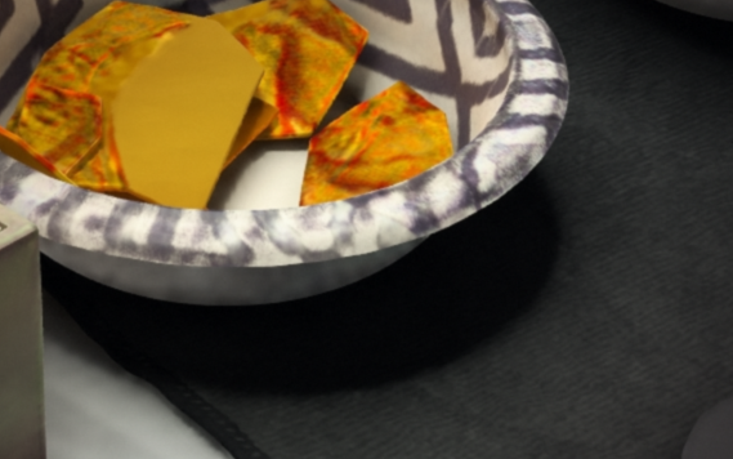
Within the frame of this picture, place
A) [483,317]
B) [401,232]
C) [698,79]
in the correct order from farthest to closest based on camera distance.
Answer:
[698,79] → [483,317] → [401,232]

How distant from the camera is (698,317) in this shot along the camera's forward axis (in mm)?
590

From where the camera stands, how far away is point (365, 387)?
56.4cm

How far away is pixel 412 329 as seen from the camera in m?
0.581

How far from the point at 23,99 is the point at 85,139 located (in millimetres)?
25

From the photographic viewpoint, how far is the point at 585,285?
1.962 ft

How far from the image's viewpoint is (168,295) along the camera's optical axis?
0.571 metres

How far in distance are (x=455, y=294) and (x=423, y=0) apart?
8.3 centimetres

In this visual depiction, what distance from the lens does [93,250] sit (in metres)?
0.540

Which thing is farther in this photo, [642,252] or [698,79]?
[698,79]

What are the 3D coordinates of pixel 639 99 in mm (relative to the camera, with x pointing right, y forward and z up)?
(68, 663, 32)

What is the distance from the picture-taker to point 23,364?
1.697ft

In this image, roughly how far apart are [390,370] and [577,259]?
0.200 feet

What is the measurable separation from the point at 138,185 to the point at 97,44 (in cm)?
5.0

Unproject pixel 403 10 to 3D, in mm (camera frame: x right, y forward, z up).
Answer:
(9, 642, 52)

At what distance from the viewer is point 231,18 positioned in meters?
0.649

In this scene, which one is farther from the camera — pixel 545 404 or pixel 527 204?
pixel 527 204

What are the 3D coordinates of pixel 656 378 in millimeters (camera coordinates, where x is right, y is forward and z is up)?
(62, 572, -32)

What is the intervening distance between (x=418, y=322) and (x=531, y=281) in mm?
31

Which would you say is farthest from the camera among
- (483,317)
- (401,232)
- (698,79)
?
(698,79)

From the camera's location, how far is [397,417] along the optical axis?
0.556 meters

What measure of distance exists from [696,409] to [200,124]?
0.436ft

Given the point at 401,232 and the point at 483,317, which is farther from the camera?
the point at 483,317
